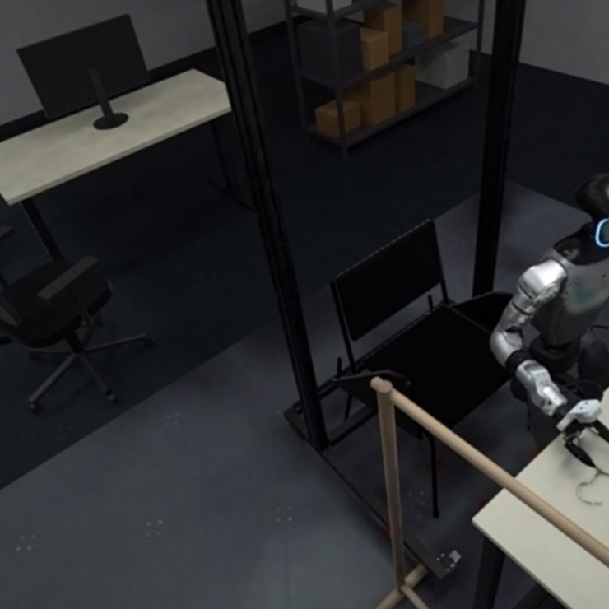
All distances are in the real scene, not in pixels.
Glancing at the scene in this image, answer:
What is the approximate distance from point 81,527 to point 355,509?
3.516 feet

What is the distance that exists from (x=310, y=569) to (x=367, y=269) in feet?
3.507

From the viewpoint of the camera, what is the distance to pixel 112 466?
7.969 feet

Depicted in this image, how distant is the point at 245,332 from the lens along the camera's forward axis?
290.7cm

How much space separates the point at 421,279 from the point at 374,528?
927 mm

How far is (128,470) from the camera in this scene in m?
2.402

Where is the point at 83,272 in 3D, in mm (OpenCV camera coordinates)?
(-878, -125, 2293)

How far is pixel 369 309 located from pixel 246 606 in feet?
3.585

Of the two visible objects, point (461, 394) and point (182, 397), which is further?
point (182, 397)

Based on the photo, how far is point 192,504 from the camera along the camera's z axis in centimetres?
224.3

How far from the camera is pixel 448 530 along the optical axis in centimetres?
201.6

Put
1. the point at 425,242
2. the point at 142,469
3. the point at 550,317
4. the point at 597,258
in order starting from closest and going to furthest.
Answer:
the point at 597,258 < the point at 550,317 < the point at 425,242 < the point at 142,469

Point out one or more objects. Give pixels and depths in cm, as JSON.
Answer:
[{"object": "wooden clothes rack", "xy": [392, 476], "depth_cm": 133.8}, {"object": "chair", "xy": [468, 370], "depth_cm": 195.2}]

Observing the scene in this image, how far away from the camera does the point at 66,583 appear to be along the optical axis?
2086mm

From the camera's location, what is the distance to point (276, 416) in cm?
249.6

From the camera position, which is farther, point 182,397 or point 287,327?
point 182,397

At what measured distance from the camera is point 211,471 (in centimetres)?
233.7

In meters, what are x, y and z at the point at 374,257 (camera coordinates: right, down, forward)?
(0.239, -0.159, 1.909)
